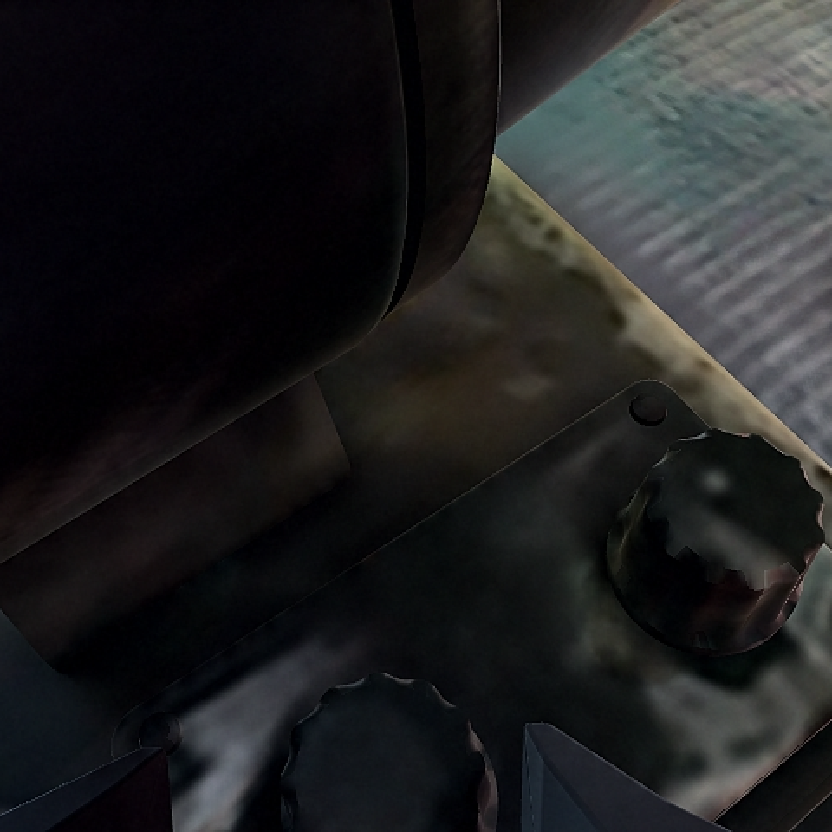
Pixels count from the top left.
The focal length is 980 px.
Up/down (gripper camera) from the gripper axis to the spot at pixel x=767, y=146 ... up
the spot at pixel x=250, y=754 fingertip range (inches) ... 1
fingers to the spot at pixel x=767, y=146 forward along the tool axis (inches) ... 8
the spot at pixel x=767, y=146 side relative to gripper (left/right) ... right
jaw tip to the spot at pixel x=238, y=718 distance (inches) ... 1
